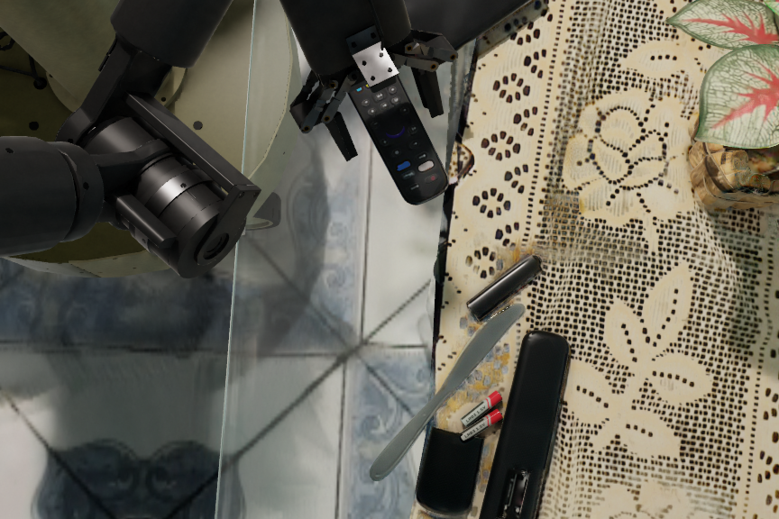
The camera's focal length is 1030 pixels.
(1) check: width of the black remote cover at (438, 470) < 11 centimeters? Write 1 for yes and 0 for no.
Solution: 1
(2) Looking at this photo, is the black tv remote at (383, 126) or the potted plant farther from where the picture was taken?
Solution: the black tv remote
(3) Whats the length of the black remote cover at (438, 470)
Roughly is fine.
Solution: 7 centimeters
